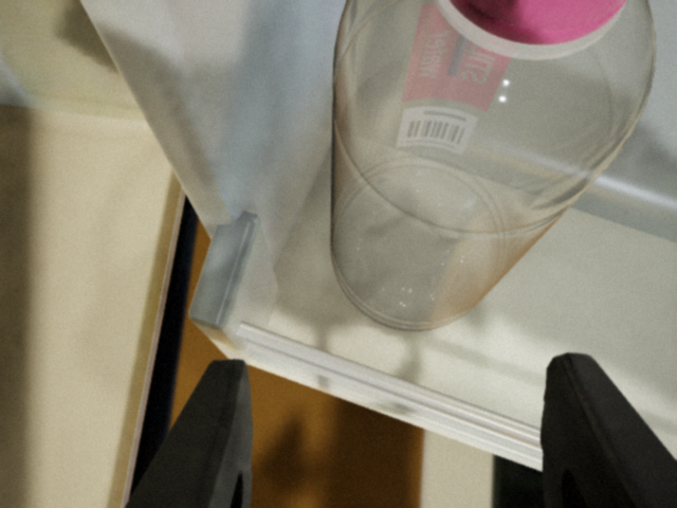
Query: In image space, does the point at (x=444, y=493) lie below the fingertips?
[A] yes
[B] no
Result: [A] yes
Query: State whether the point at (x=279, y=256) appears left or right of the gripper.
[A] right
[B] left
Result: [B] left
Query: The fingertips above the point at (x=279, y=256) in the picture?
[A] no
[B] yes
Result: [A] no
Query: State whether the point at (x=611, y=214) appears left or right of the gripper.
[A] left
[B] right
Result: [B] right
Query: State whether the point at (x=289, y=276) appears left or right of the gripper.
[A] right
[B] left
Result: [B] left
